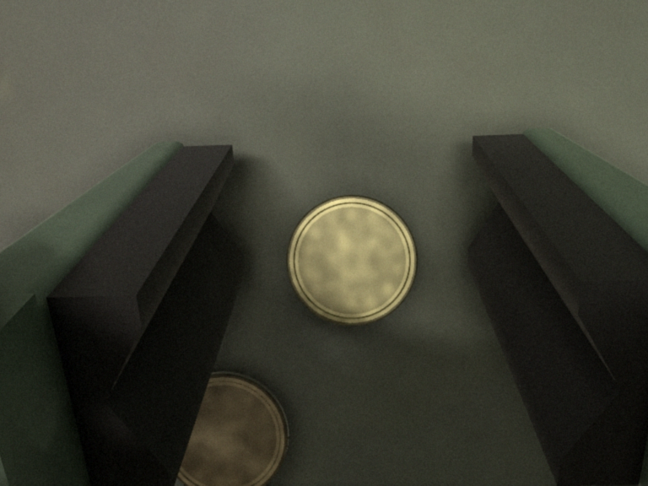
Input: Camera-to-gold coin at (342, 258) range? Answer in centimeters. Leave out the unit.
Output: 11.2
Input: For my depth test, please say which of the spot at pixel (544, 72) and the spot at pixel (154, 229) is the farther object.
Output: spot at pixel (544, 72)
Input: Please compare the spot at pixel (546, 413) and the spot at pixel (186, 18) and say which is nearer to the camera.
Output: spot at pixel (546, 413)
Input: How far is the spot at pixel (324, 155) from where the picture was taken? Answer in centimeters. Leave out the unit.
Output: 11.4
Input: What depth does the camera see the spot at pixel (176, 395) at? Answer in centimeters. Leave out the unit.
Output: 6.9
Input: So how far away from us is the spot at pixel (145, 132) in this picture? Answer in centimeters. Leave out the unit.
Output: 11.5
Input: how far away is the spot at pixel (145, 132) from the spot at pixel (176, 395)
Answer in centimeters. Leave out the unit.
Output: 6.0
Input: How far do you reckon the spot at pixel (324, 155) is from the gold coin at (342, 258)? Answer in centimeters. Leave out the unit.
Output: 1.8
